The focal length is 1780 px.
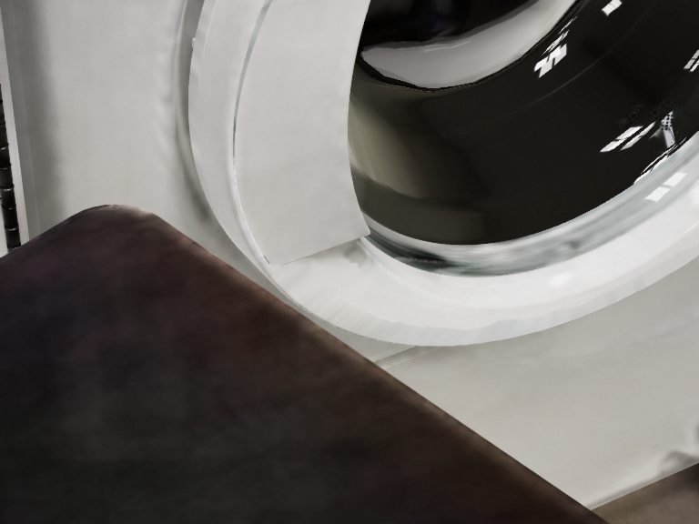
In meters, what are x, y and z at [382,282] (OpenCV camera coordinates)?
(0.019, 0.012, 1.044)

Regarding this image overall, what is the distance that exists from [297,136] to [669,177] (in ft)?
1.173

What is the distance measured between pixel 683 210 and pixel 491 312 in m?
0.164

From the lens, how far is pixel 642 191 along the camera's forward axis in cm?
118.9

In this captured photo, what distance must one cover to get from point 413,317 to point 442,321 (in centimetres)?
2.5

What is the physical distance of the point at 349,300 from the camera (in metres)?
1.034

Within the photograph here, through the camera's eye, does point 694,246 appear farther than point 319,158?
Yes

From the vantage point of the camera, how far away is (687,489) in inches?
59.32

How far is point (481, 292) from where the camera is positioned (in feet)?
3.654

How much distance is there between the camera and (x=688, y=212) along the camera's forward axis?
1.181 m

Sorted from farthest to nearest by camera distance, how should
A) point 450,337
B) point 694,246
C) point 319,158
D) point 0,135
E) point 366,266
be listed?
point 694,246 → point 450,337 → point 366,266 → point 319,158 → point 0,135

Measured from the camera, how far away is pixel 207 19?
89.6 cm

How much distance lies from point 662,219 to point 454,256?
0.511 feet

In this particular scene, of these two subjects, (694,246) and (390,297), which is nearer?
(390,297)

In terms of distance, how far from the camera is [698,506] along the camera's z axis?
1.494 meters

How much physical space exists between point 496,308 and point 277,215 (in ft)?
0.694

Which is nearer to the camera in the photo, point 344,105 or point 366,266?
point 344,105

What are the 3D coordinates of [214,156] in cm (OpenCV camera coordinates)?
(-7.1, -5.5, 92.9)

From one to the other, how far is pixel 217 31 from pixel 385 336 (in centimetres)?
25.3

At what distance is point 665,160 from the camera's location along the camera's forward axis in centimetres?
119.4

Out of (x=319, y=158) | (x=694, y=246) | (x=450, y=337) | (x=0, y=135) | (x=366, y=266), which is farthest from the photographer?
(x=694, y=246)

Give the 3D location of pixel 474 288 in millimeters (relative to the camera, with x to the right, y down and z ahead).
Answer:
(78, 17, 1112)

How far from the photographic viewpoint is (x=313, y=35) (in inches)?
35.15
